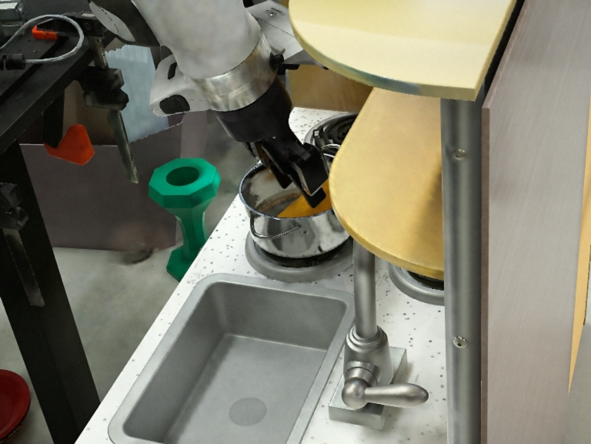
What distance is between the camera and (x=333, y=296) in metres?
1.098

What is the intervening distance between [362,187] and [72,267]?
4.551ft

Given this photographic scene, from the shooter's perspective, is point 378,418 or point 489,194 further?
point 378,418

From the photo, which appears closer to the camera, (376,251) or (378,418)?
(376,251)

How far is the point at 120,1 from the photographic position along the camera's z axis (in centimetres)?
95.9

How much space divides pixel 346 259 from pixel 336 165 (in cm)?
28.9

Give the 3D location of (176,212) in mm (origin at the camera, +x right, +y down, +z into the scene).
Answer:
(-222, -18, 1946)

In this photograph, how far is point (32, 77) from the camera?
127.0cm

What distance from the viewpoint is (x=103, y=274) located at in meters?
2.090

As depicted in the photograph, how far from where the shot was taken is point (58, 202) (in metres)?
2.088

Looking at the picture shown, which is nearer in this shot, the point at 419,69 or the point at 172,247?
the point at 419,69

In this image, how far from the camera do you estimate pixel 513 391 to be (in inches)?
34.90

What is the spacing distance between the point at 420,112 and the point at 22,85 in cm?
56.1

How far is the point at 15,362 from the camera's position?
190.9 centimetres

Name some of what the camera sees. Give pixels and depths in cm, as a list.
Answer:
- tap spout [362,311]: 91.9 cm
- grey cable [58,58]: 124.6 cm
- green stand [176,185]: 200.0 cm
- tap lever [357,383]: 92.5 cm

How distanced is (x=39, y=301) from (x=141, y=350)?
227 millimetres

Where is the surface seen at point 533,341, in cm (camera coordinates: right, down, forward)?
(22.6, 11.3, 99.0)

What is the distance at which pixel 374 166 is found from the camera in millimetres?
853
